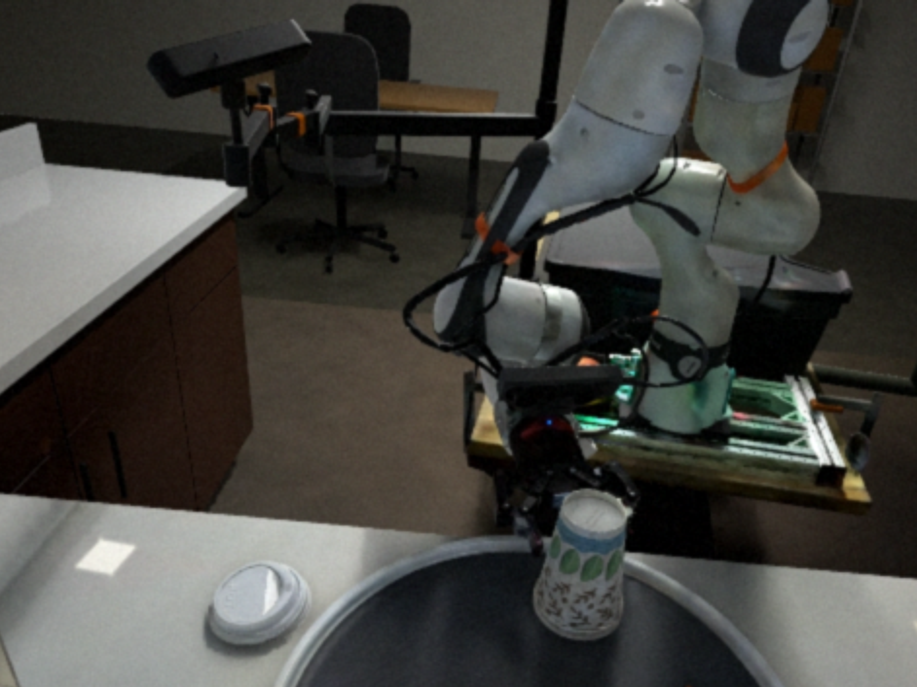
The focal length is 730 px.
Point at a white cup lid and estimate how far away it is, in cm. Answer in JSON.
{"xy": [267, 612], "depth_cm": 68.4}
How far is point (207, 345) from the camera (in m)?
1.86
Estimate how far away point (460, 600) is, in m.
0.72
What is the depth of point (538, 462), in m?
0.78
